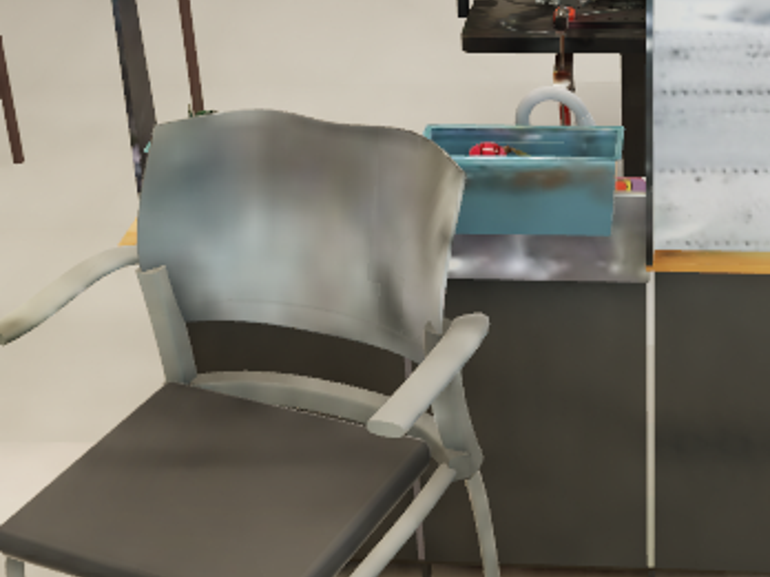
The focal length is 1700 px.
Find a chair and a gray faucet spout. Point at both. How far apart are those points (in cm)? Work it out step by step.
Chair: pixel (226, 231), depth ≈ 216.9 cm
Gray faucet spout: pixel (523, 111), depth ≈ 223.6 cm
Difference in the image plane ≈ 40.7 cm
Depth difference = 223.6 − 216.9 = 6.7 cm
Distance = √(difference in the image plane² + depth difference²) = √(40.7² + 6.7²) = 41.2 cm
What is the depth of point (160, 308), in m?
2.171
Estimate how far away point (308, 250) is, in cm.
215.3
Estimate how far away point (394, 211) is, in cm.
209.2
